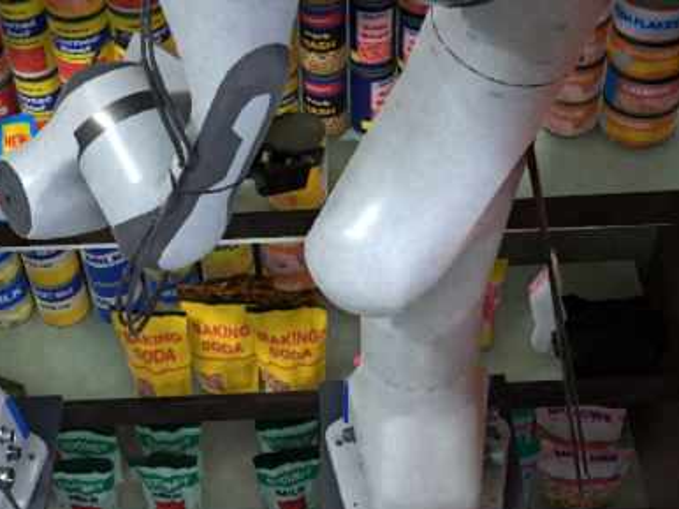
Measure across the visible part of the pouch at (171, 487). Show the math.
Physical size ≈ 8.7 cm
Endpoints: (142, 492), (200, 483)
Apparent size = √((200 - 142)² + (492 - 483)²) = 59 px
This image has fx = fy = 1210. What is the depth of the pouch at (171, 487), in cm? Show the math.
Distance = focal length · physical size / apparent size = 1210 · 8.7 / 59 = 178.4 cm
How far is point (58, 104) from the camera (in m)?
1.012
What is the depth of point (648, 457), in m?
1.692
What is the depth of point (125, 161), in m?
0.972
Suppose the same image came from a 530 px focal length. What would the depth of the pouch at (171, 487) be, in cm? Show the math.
Distance = focal length · physical size / apparent size = 530 · 8.7 / 59 = 78.2 cm
